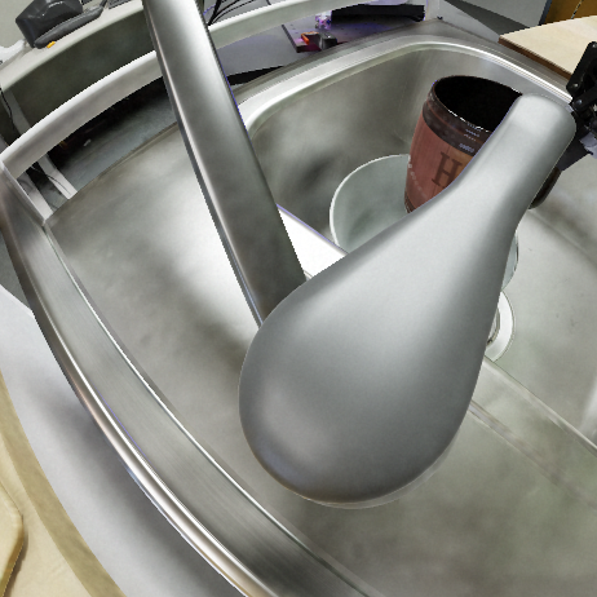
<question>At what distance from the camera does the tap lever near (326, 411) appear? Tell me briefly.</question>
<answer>Roughly 0.051 m from the viewpoint.</answer>
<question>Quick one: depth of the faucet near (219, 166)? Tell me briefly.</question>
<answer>The faucet near (219, 166) sits about 0.124 m away.</answer>
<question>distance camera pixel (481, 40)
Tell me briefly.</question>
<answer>I'd estimate 0.350 m.</answer>
